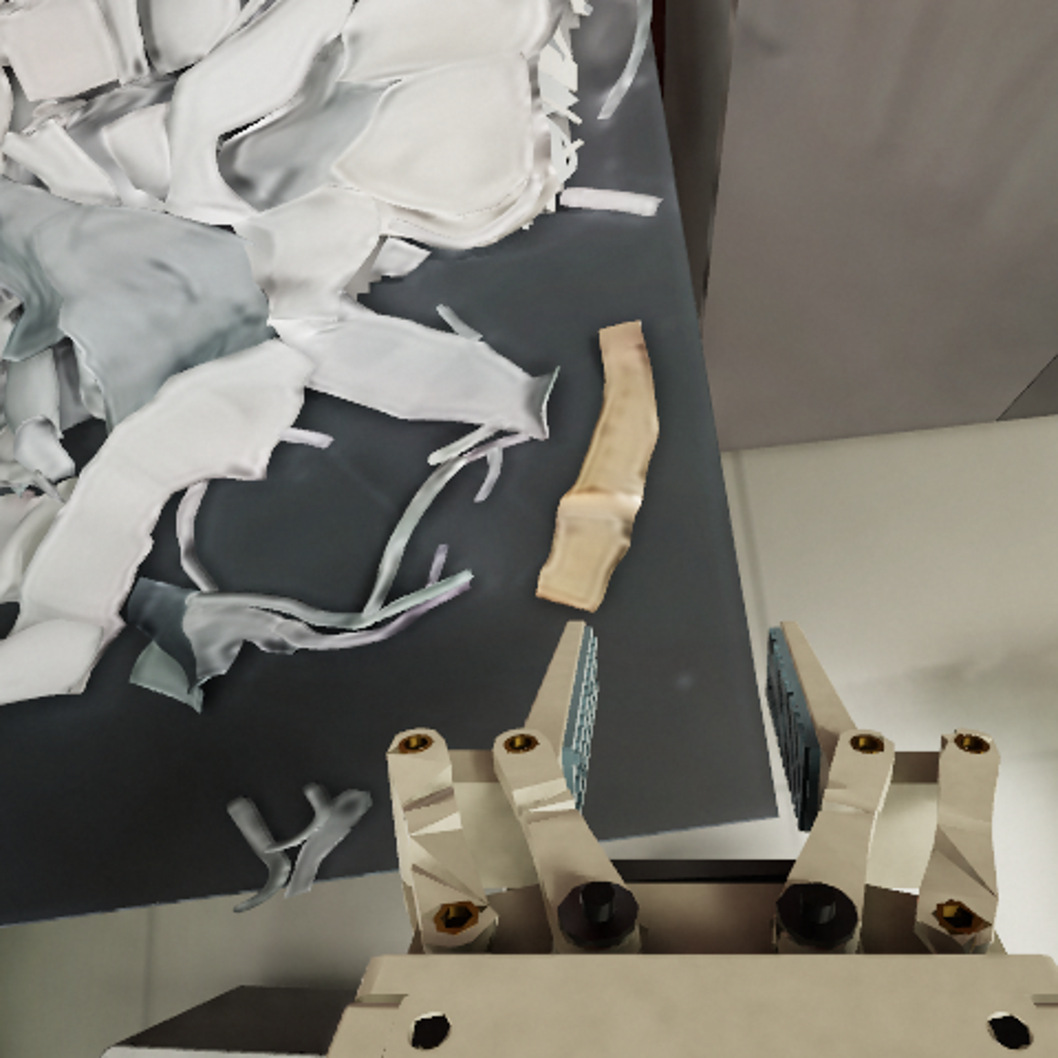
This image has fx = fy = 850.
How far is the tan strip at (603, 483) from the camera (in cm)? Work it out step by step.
Physical size ≈ 13.1 cm
Endpoints: (573, 606), (641, 333)
Size in pixels = √((641 − 573)² + (606 − 333)²) = 281 px
Depth = focal length × physical size ÷ size in pixels = 850 × 13.1 ÷ 281 = 39.6 cm
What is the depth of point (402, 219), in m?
0.42
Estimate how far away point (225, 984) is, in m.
1.02
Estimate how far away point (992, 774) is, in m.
0.14
